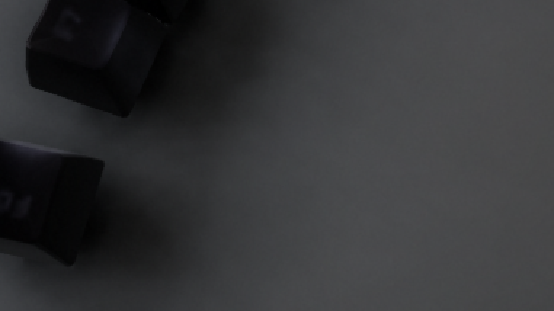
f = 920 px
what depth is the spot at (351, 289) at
14.4 cm
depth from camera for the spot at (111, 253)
14.7 cm
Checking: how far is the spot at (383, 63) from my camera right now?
15.6 cm
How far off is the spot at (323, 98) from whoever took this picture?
15.4 cm
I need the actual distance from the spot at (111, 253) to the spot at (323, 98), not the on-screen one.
4.3 cm
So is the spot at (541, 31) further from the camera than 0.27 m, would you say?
No
